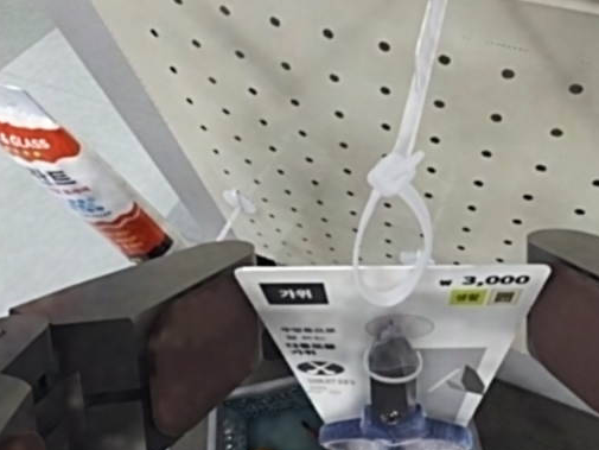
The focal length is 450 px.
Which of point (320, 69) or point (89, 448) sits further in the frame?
point (320, 69)

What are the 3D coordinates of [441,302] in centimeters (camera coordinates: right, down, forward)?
(3.9, 2.0, 12.0)

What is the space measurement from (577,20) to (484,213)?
15.0cm

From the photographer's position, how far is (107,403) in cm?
10.8

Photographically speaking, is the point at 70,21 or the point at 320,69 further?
the point at 70,21

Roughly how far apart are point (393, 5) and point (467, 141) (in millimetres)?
87

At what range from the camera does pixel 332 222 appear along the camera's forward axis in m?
0.388

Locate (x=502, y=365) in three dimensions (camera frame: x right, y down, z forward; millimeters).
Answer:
(288, 191, 626)

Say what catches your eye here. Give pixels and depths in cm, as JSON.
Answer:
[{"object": "glue tube", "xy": [14, 133], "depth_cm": 21.6}, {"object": "scissors", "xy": [365, 344], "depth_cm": 15.0}]

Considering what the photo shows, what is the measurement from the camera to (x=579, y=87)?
0.201 m

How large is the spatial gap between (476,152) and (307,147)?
0.117 m

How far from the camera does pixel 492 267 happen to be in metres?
0.102

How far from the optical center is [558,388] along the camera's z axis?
24.05 inches

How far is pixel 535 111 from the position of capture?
184 mm

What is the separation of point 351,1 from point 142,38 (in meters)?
0.153

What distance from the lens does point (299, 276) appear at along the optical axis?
0.372 ft

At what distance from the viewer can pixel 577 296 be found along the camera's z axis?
98mm
